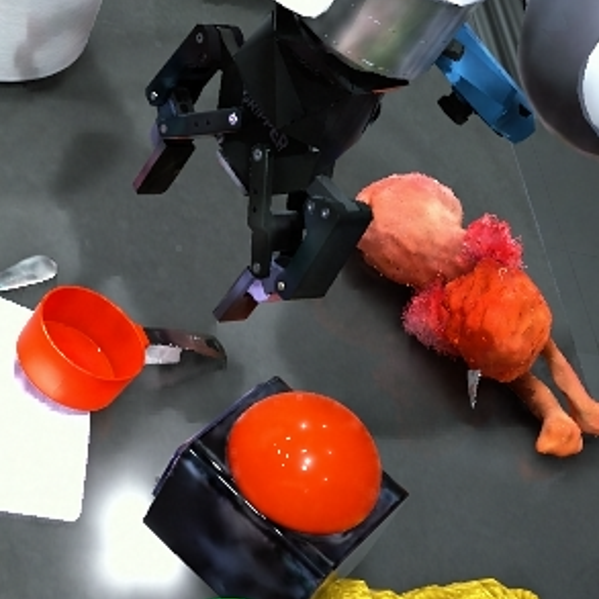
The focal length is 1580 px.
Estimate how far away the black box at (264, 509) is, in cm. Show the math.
True size ≈ 13.1 cm
Endpoints: (200, 577), (355, 415)
Size in pixels = √((355 − 200)² + (577 − 415)²) = 224 px
Distance = focal length × true size ÷ size in pixels = 1580 × 13.1 ÷ 224 = 92.4 cm
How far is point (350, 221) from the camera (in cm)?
76.3
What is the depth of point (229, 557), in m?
0.884
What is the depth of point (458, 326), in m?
1.073
